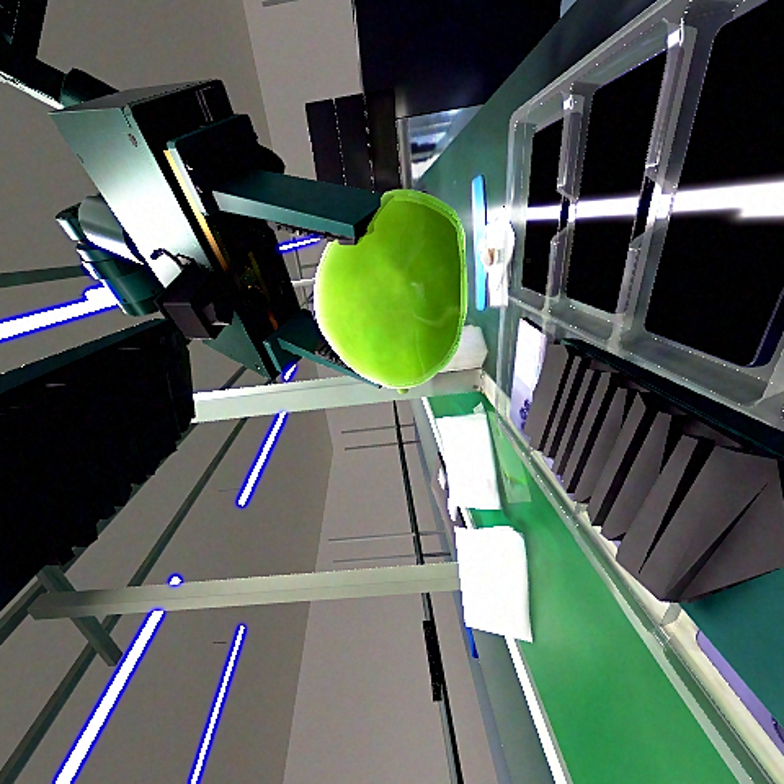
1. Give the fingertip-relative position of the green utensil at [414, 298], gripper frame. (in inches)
right by 0.6, then up by 0.5, then forward by 1.6
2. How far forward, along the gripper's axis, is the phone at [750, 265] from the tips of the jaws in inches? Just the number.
4.5
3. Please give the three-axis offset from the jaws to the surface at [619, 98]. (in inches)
right by 7.2, then up by 4.7, then forward by 9.6
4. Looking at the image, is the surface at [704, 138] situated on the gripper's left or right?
right
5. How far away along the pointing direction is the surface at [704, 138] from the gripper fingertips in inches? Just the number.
6.4
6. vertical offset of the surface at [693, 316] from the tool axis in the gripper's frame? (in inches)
down by 0.6
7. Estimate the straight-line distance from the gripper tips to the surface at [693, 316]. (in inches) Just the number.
9.7
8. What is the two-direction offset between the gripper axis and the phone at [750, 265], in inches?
right by 7.8, then up by 0.6
